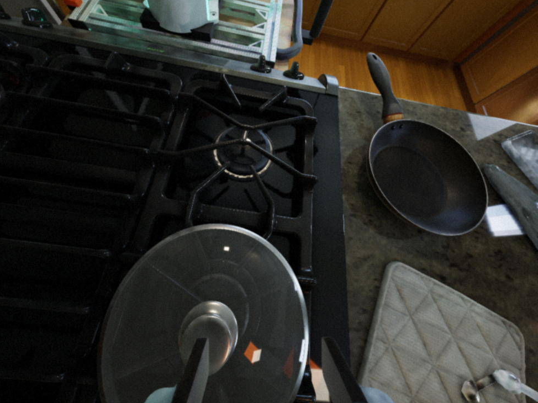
Should you shift left or right to be lined up with the frying pan near [400, 171]?
Right.
How far from the tips of my gripper is point [105, 279]?
20.2 cm.
To aim the TCP right at point [193, 208], is that up or down in the image?
Up.
How far to the left or right of where the gripper is pointing is point [193, 208]?
8.1 cm to the left.
Compute the distance along the gripper's forward axis from the finger tips to the frying pan near [400, 171].
23.3 cm.
Along the direction of approach, how far does point [193, 208] lie ahead of the tips?
11.9 cm.
Where is the frying pan near [400, 171] vertically relative to where my hand is pointing, in the wrist camera image?
12.4 cm up.
